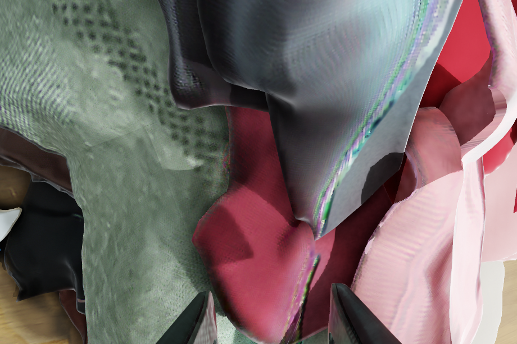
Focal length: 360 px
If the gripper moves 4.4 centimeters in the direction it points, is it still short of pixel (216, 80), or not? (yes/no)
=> No.
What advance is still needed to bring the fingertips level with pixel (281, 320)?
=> ~2.2 centimeters.
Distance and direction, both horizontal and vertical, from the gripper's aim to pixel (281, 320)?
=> Right 0.4 centimeters, down 2.9 centimeters.
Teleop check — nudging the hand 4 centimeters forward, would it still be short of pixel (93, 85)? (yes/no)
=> Yes.
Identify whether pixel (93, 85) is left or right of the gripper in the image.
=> Left.
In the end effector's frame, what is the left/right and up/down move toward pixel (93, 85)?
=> Left 6.0 centimeters, up 4.8 centimeters.
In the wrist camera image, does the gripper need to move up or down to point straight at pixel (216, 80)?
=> Up.
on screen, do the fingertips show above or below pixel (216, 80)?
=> Below.
